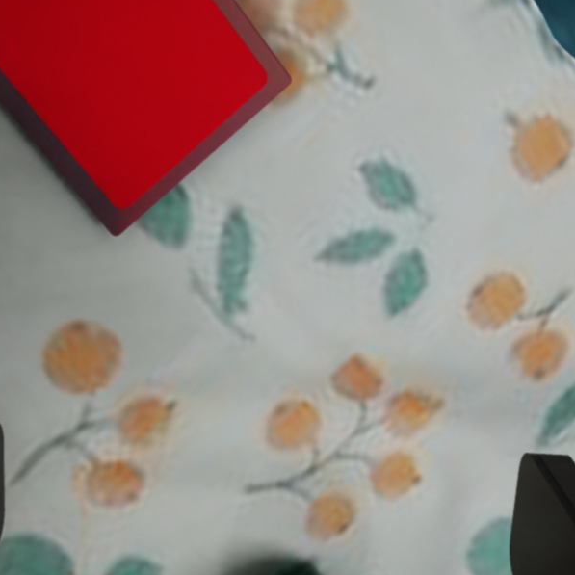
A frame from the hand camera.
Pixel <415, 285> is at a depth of 34 cm.
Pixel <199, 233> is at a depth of 32 cm.
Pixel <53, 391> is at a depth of 33 cm.
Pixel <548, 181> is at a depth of 33 cm.
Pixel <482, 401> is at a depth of 35 cm.
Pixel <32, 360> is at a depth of 32 cm.
